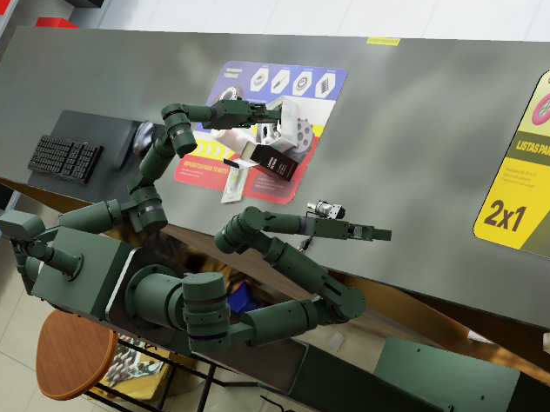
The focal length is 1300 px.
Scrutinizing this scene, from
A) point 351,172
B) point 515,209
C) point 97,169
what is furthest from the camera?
point 97,169

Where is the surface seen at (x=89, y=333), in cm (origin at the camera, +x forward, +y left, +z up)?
(427.6, 61.1, -41.9)

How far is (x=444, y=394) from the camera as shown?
3.625m

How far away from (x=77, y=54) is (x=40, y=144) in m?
0.377

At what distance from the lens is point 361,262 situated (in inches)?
119.15

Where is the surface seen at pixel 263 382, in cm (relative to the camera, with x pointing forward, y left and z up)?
(322.8, 2.9, -43.7)

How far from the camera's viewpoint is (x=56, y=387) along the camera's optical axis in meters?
4.286

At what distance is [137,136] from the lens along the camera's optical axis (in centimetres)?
398.6

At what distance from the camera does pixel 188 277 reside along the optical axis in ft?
8.799

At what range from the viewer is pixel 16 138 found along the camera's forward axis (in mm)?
4729

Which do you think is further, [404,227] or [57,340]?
[57,340]

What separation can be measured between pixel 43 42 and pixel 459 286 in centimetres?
262.4

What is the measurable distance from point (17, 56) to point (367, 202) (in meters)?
2.359

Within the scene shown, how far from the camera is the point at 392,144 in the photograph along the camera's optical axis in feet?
10.246

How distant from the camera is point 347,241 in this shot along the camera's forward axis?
309.6 cm

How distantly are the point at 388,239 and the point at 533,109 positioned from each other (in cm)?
42.2

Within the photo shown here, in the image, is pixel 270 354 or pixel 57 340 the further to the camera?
pixel 57 340

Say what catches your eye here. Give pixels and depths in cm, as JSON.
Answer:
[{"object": "silver black mouse", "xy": [140, 142], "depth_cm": 396.5}, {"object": "open box", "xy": [291, 125], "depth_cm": 342.5}, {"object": "small black carton", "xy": [268, 156], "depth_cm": 331.2}, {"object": "keyboard", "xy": [71, 160], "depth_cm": 427.5}, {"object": "brown wooden stool", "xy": [63, 363], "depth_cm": 431.2}]
